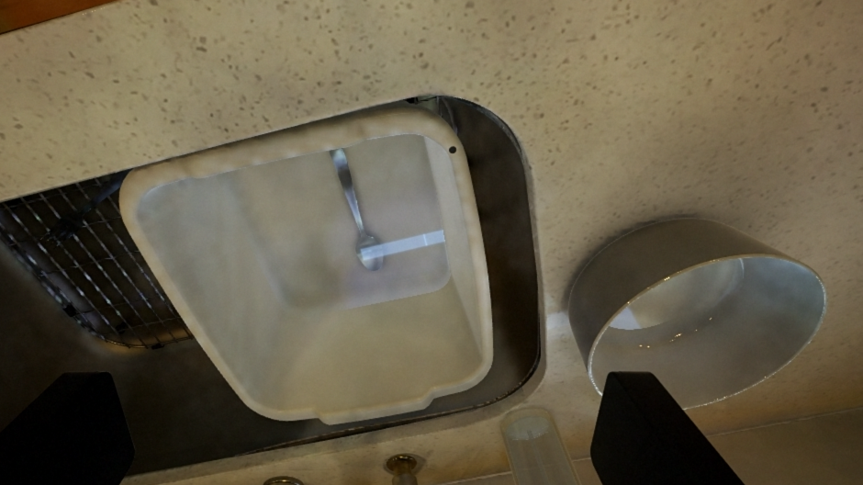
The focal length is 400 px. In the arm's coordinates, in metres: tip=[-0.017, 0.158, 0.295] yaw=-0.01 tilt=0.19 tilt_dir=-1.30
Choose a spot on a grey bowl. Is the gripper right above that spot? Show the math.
Grey bowl: pixel (648, 305)
Where the gripper would land: (367, 91)
Error right in the image ≈ 0.259 m
Error up in the image ≈ -0.207 m
Image right, in the arm's axes = (cos(yaw), sin(yaw)) = (cos(-0.01), sin(-0.01)) = (1.000, -0.010)
Image up, in the arm's axes = (-sin(yaw), cos(yaw)) = (0.010, 1.000)
Move = error right × image right + error up × image up = 0.259 × (1.000, -0.010) + (-0.207) × (0.010, 1.000) = (0.257, -0.210) m
Target = tip + move = (-0.017, 0.158) + (0.257, -0.210) = (0.240, -0.052) m
Length of the move = √(0.257² + (-0.210)²) = 0.332 m
Lined up (within 0.02 m)? 0.332 ≥ 0.02, so no
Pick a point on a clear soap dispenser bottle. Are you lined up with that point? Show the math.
Clear soap dispenser bottle: pixel (528, 449)
Where the gripper would land: (367, 91)
Error right in the image ≈ 0.156 m
Error up in the image ≈ -0.369 m
Image right, in the arm's axes = (cos(yaw), sin(yaw)) = (cos(-0.01), sin(-0.01)) = (1.000, -0.010)
Image up, in the arm's axes = (-sin(yaw), cos(yaw)) = (0.010, 1.000)
Move = error right × image right + error up × image up = 0.156 × (1.000, -0.010) + (-0.369) × (0.010, 1.000) = (0.152, -0.371) m
Target = tip + move = (-0.017, 0.158) + (0.152, -0.371) = (0.135, -0.213) m
Length of the move = √(0.152² + (-0.371)²) = 0.401 m
Lined up (within 0.02 m)? 0.401 ≥ 0.02, so no
